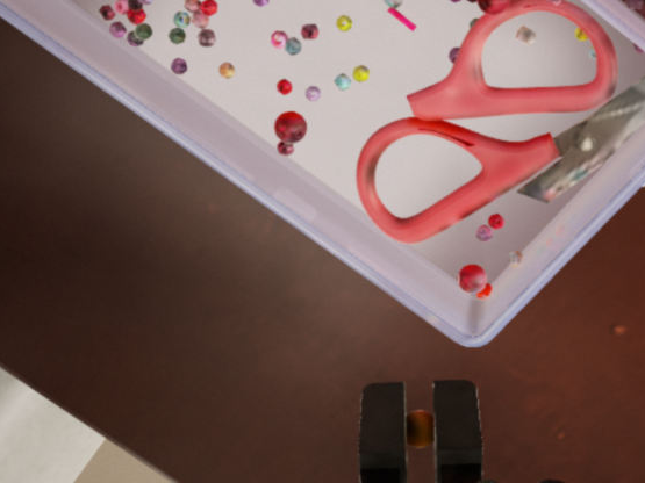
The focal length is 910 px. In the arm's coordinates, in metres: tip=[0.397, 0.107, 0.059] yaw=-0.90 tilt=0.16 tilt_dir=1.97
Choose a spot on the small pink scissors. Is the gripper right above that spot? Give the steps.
Small pink scissors: at (489, 184)
Going straight down, the gripper lands at: (440, 320)
Error right in the image ≈ 0.011 m
Error up in the image ≈ 0.036 m
Image right, in the arm's axes = (cos(yaw), sin(yaw)) = (cos(-0.90), sin(-0.90)) = (0.622, -0.783)
Image up, in the arm's axes = (-sin(yaw), cos(yaw)) = (0.783, 0.622)
Move = error right · image right + error up · image up = 0.011 · (0.622, -0.783) + 0.036 · (0.783, 0.622) = (0.035, 0.014) m
Target = tip + move = (0.397, 0.107) + (0.035, 0.014) = (0.432, 0.121) m
Length of the move = √(0.035² + 0.014²) = 0.038 m
Lined up (within 0.02 m)? 0.038 ≥ 0.02, so no
